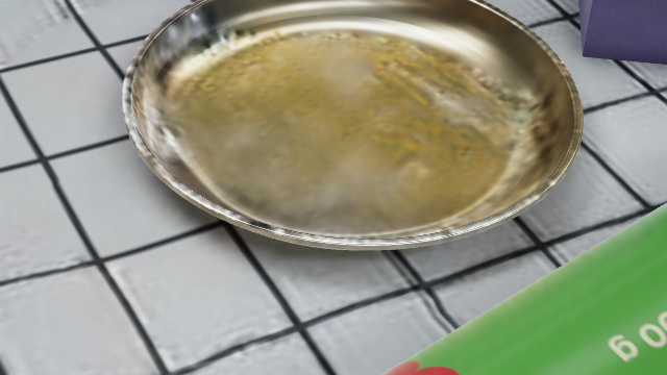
Q: distance between the silver round plate at column 447, row 152 and the spot at column 578, row 311?
A: 10 cm
B: 15 cm
B
Is the spot at column 120, row 105 nearer the camera than the spot at column 545, row 277 is?
A: No
B: Yes
A
What depth would a depth sensor at the camera report for the silver round plate at column 447, row 152?
A: 139 cm
B: 42 cm
C: 77 cm
D: 253 cm
B
Quick one: depth of the spot at column 578, row 311?
A: 51 cm
B: 28 cm
C: 15 cm
B
Does the spot at column 419, row 40 appear closer to the camera than the spot at column 204, row 333 in this picture?
A: No
B: Yes
A
